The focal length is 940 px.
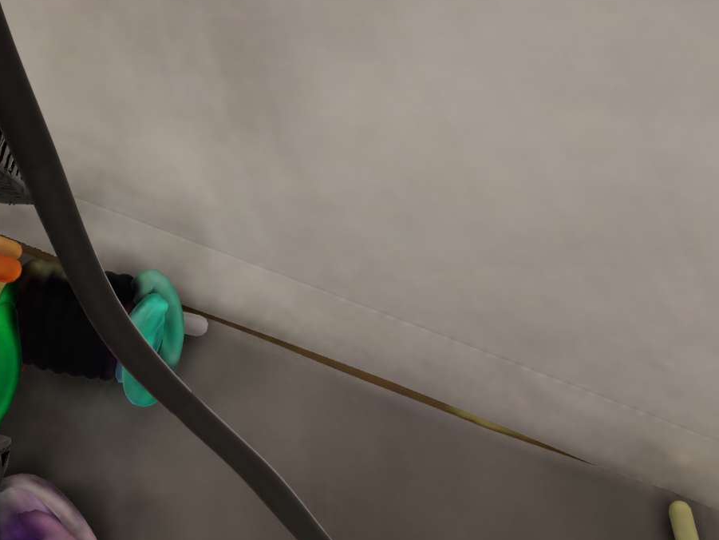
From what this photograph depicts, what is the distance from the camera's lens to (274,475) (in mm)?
124

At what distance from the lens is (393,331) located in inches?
11.48

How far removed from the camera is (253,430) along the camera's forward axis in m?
0.275

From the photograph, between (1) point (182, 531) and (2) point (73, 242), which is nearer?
(2) point (73, 242)

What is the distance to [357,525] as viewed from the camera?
0.874 ft

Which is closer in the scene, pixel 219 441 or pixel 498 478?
pixel 219 441

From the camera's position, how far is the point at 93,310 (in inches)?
3.89

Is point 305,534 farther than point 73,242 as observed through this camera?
Yes

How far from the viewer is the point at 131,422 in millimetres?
269

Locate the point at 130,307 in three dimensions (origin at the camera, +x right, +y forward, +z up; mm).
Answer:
(-60, 247, -10)

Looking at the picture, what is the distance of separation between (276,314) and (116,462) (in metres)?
0.067

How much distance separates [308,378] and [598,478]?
0.307 ft

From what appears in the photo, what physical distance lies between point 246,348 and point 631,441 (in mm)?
123

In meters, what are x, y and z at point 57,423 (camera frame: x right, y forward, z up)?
(-0.085, 0.264, -0.043)

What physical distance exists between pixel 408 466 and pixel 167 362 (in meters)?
0.077

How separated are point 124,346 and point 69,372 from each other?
0.526 ft

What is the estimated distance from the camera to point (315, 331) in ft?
0.969

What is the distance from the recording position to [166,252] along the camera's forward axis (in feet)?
0.964

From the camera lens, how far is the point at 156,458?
0.869 feet

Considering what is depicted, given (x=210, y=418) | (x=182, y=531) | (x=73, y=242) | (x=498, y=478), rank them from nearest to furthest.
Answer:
(x=73, y=242)
(x=210, y=418)
(x=182, y=531)
(x=498, y=478)

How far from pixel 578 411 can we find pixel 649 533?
1.61 inches

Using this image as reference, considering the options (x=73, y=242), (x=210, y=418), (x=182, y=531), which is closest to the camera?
(x=73, y=242)

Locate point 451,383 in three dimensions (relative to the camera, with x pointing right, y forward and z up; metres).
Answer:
(0.029, 0.295, -0.036)
